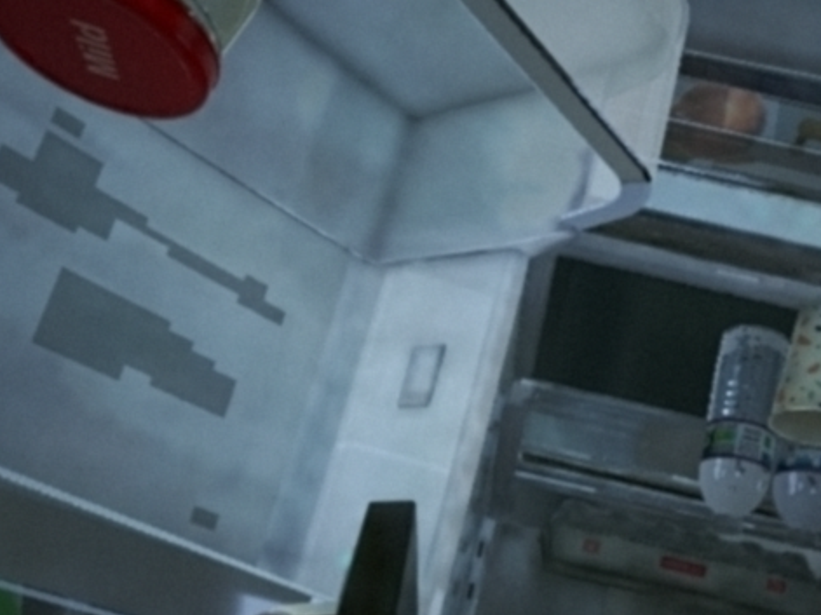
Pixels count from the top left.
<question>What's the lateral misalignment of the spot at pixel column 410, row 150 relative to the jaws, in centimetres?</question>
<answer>left 7.3 centimetres</answer>
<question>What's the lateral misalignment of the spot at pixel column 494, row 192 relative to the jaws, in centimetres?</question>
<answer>left 2.8 centimetres</answer>
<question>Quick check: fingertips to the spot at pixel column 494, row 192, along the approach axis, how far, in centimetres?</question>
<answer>around 36.9 centimetres</answer>
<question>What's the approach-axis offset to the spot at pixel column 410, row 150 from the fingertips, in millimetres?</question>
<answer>around 432 millimetres</answer>
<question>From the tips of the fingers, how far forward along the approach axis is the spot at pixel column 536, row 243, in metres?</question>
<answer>around 0.331 metres</answer>
